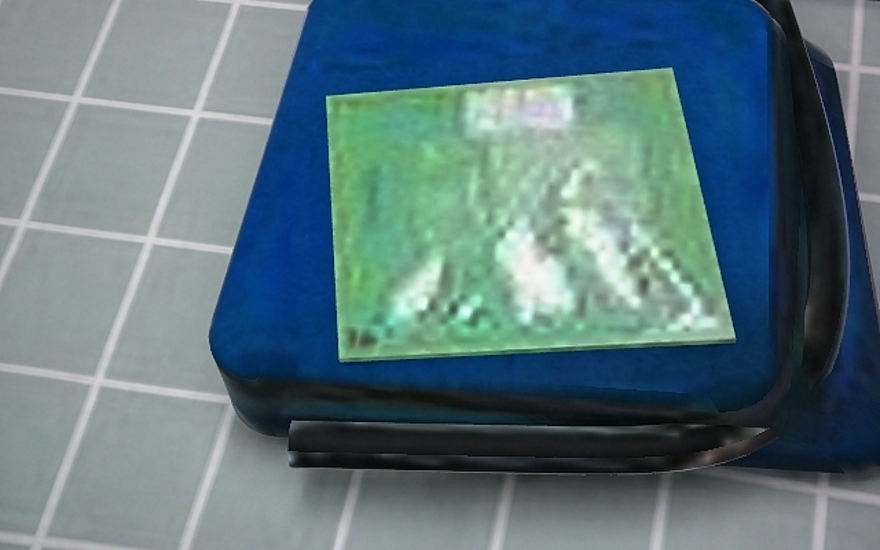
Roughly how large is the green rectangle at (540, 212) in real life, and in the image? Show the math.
Actual size ≈ 9.3 cm
Edge pixels: (333, 223), (705, 205)
Apparent size = √((705 − 333)² + (223 − 205)²) = 372 px
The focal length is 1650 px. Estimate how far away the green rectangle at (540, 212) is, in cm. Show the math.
Depth = focal length × actual size ÷ apparent size = 1650 × 9.3 ÷ 372 = 41.3 cm
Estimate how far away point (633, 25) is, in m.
0.45
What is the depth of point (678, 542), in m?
0.41
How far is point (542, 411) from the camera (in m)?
0.39
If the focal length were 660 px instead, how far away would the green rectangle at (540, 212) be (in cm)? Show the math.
Depth = focal length × actual size ÷ apparent size = 660 × 9.3 ÷ 372 = 16.5 cm
